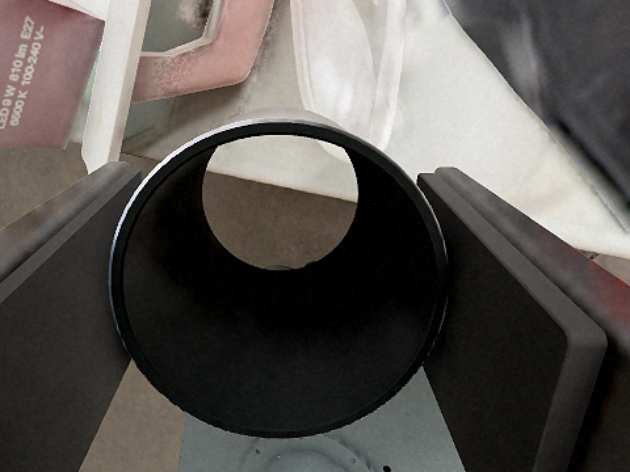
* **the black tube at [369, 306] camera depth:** 4 inches.
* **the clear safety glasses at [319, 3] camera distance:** 9 inches.
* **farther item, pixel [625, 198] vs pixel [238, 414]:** Pixel [625, 198].
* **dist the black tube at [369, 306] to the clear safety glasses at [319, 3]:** 7 inches.
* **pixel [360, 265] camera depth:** 5 inches.
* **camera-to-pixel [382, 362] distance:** 3 inches.
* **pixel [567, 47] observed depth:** 9 inches.
